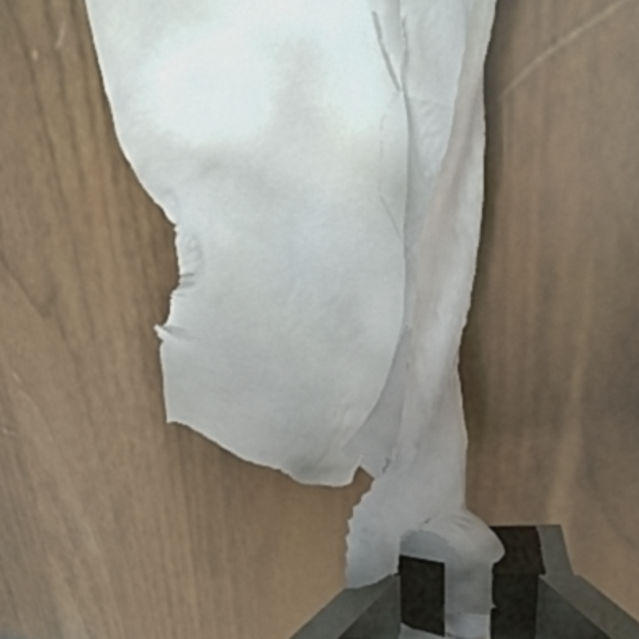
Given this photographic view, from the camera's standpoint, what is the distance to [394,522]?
143mm

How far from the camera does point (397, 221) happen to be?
18.8 cm

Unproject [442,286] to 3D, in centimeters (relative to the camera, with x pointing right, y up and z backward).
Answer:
(2.0, 0.5, -12.9)

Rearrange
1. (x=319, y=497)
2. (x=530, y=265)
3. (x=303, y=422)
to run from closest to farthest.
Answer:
(x=530, y=265)
(x=303, y=422)
(x=319, y=497)

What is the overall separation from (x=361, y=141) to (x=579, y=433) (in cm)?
8.7

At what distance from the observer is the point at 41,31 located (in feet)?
0.721

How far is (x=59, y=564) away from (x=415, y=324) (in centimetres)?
21.9

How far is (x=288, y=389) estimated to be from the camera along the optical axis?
21.6 centimetres

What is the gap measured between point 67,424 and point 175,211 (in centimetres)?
9.0

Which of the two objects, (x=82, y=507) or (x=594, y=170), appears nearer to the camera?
(x=594, y=170)

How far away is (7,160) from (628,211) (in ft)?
0.556

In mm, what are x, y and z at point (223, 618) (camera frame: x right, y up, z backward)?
(-30, -95, -271)

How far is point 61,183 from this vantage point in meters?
0.235

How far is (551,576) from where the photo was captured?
144 mm

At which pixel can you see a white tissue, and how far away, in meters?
(342, 131), 0.188 meters

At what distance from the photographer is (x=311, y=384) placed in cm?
21.3

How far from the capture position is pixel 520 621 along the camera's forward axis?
14.9 cm

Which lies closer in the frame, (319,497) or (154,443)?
(319,497)
